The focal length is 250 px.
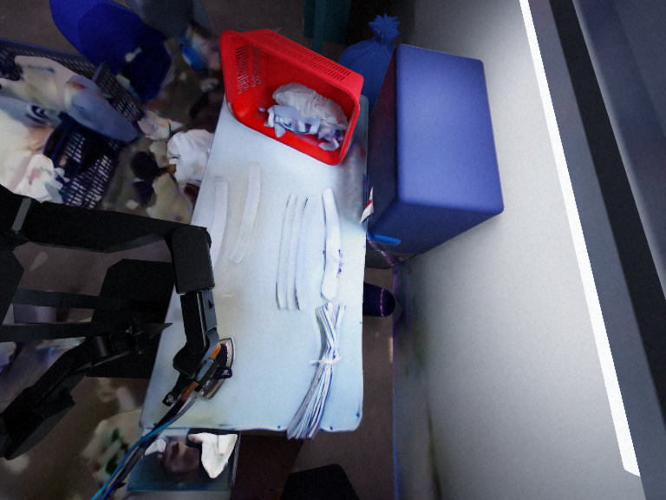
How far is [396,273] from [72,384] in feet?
5.294

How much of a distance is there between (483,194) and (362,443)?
5.208 feet

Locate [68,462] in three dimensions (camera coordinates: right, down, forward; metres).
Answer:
(-1.412, 1.134, 1.315)

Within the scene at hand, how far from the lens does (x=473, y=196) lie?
0.792m

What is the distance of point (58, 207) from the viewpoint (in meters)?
0.537

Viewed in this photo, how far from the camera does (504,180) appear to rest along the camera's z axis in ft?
2.838

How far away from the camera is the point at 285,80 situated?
1157 millimetres

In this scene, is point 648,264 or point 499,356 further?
point 499,356

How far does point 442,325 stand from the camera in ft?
3.761

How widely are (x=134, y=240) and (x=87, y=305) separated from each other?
1.635ft

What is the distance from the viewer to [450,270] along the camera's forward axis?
44.39 inches

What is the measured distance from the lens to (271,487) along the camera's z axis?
1185 mm

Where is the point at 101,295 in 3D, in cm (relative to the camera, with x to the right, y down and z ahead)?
(-124.3, 24.5, 132.2)

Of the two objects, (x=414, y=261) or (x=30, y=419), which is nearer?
(x=30, y=419)

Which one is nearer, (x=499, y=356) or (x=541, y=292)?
(x=541, y=292)

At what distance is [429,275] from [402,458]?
106.5 centimetres

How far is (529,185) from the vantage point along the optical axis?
0.764 meters
